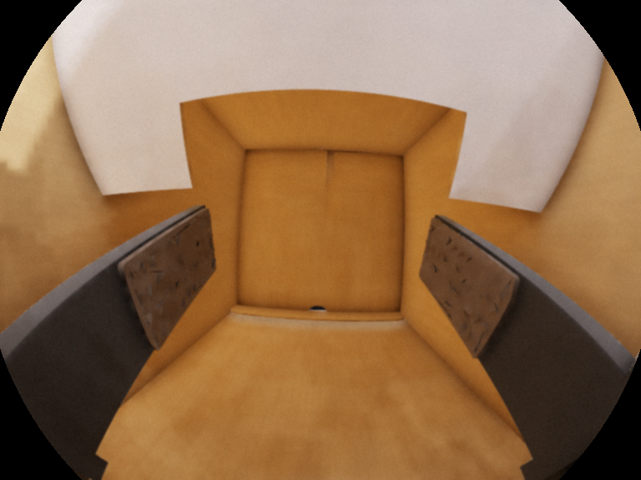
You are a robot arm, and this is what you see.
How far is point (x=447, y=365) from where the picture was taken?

123 millimetres.

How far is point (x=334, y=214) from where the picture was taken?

238 millimetres.

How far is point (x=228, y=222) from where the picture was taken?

209 millimetres.

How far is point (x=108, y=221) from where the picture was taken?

69 millimetres.

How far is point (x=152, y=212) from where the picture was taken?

100 millimetres.

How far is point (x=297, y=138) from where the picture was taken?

211 millimetres.

